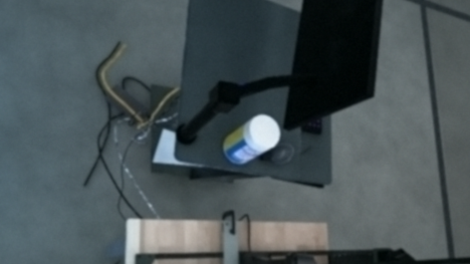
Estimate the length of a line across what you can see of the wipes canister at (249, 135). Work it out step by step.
Physical span: about 10.0 cm
Edges: (243, 125), (259, 153)
Span in the image = sqrt((259 - 243)^2 + (153 - 125)^2) = 32 px
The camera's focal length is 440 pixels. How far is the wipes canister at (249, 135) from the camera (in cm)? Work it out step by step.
Distance = focal length * physical span / span in the image = 440 * 10.0 / 32 = 137.5 cm
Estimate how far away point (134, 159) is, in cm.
223.8
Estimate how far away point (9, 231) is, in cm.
192.1
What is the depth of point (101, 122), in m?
2.19
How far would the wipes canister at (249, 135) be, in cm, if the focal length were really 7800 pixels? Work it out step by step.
Distance = focal length * physical span / span in the image = 7800 * 10.0 / 32 = 2437.5 cm
